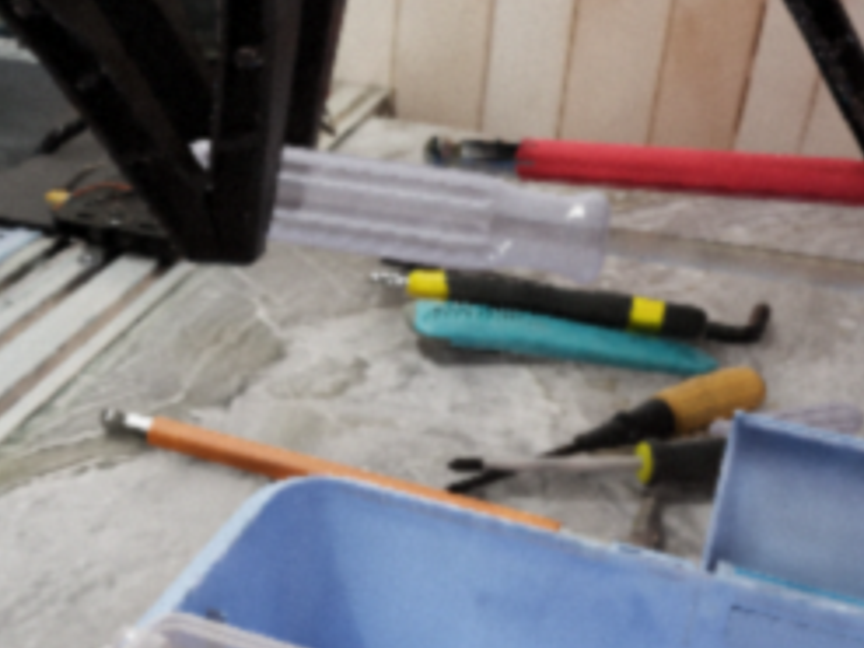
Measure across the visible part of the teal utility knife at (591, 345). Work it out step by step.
Physical span ≈ 14.7 cm
Opposite edges: (402, 318), (719, 364)
Span in pixels = √((719 − 402)² + (364 − 318)²) = 320 px
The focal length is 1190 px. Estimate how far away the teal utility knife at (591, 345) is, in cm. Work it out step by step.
Depth = focal length × physical span ÷ span in pixels = 1190 × 14.7 ÷ 320 = 54.7 cm
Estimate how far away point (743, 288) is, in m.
0.648
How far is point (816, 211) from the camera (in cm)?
78.6
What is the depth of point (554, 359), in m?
0.548
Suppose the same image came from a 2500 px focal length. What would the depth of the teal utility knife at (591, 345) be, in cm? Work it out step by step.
Depth = focal length × physical span ÷ span in pixels = 2500 × 14.7 ÷ 320 = 114.8 cm
